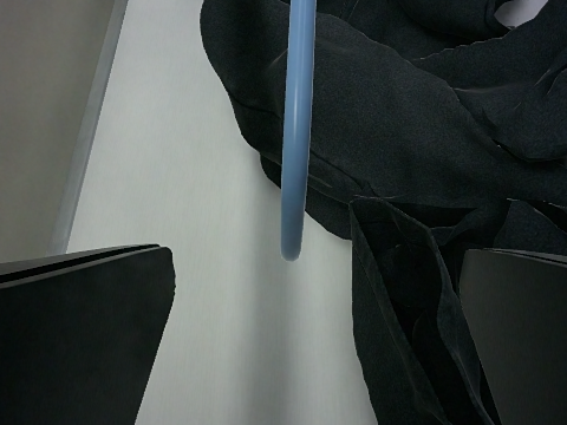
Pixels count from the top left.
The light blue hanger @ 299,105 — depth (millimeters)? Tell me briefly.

The depth of the light blue hanger @ 299,105 is 73 millimeters.

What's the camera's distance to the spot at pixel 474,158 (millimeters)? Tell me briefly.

Looking through the camera, the spot at pixel 474,158 is about 341 millimeters away.

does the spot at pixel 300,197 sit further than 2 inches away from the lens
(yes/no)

yes

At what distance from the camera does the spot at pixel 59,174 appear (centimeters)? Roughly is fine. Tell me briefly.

The spot at pixel 59,174 has a depth from the camera of 60 centimeters.

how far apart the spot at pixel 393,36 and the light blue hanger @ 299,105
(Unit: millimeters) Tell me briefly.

From the spot at pixel 393,36 to the light blue hanger @ 299,105 it is 421 millimeters.

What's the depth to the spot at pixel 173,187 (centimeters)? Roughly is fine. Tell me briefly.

From the lens, the spot at pixel 173,187 is about 50 centimeters away.

